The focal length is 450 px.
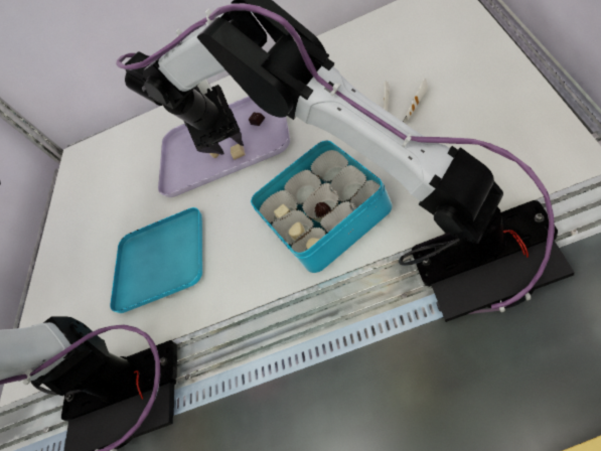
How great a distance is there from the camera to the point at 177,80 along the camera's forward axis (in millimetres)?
695

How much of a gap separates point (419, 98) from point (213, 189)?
1.478 ft

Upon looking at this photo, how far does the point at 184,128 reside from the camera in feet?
3.721

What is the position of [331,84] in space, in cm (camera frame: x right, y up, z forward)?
(4.1, 16.6, 54.5)

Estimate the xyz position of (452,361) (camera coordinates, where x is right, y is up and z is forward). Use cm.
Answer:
(19.8, -17.7, 55.2)

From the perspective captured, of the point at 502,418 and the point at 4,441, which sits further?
the point at 4,441

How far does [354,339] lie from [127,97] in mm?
953

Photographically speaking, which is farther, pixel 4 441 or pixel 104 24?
pixel 104 24

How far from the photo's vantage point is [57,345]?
63.6cm

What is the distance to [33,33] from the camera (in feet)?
3.720

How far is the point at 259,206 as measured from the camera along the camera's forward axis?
32.73 inches

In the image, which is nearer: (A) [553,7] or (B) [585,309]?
(B) [585,309]

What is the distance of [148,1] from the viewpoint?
3.610 ft

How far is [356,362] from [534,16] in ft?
2.602

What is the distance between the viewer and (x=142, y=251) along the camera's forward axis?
0.945 m

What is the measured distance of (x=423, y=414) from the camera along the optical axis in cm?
53.1

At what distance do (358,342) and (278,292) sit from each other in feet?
0.571
